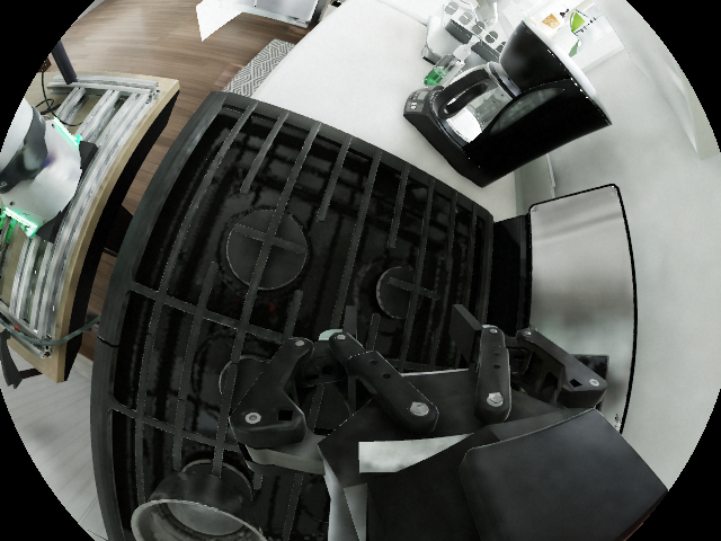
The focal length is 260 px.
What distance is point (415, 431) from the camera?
0.06 m

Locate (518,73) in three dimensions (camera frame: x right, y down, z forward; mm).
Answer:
(247, -307, 273)

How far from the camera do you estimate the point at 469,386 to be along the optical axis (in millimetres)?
84

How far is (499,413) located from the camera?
0.06 meters

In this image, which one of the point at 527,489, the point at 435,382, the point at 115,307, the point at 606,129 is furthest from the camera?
the point at 606,129

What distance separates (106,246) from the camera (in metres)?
0.34

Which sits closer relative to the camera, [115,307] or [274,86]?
[115,307]

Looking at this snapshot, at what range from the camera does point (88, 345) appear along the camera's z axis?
73.5cm

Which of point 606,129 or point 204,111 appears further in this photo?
point 606,129

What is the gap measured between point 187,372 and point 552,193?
739mm

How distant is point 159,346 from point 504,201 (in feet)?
2.29

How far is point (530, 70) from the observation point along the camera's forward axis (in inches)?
9.90

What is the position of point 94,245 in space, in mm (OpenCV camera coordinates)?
(-469, -45, 287)

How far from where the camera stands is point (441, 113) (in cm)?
36.9

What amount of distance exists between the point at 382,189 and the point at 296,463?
1.264 feet

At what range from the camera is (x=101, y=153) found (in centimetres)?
24.0

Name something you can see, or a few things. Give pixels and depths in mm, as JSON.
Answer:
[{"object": "black coffee maker", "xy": [530, 135], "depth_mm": 330}, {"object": "stove grate", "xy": [98, 388], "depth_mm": 171}, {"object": "soap pump bottle", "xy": [445, 70], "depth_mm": 440}, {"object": "dish rack utensil caddy", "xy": [454, 29], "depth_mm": 407}, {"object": "glass coffee carafe", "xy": [472, 89], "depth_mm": 334}]

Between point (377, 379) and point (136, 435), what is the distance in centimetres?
32.3
